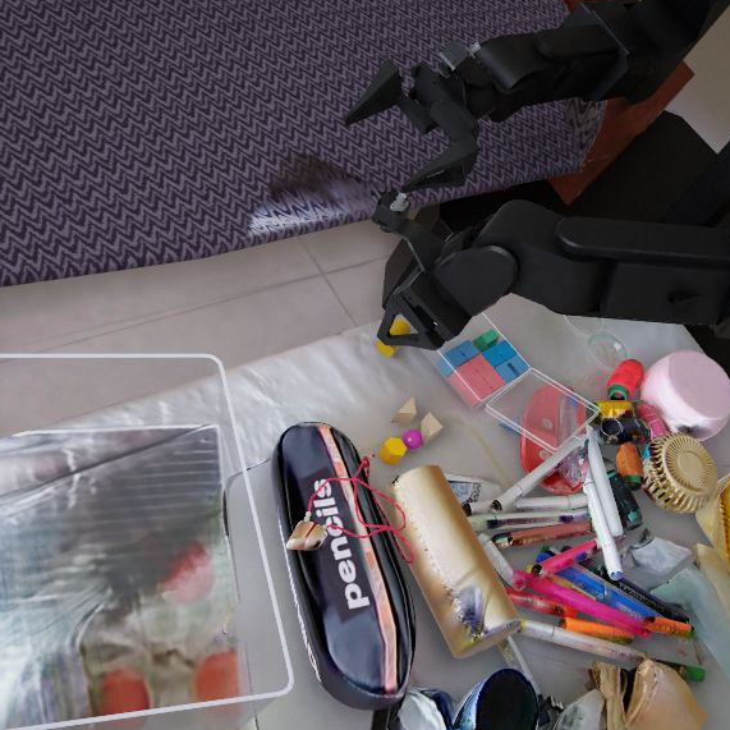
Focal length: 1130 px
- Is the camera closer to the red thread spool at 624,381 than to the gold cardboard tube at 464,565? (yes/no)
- no
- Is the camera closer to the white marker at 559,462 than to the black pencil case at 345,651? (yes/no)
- no
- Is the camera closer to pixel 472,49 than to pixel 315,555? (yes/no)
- no
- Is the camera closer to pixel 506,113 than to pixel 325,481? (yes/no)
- no
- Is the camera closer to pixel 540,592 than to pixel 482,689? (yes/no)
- no
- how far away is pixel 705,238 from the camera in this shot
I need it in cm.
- 96.0 centimeters
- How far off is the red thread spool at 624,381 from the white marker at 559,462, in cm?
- 15.1 centimeters
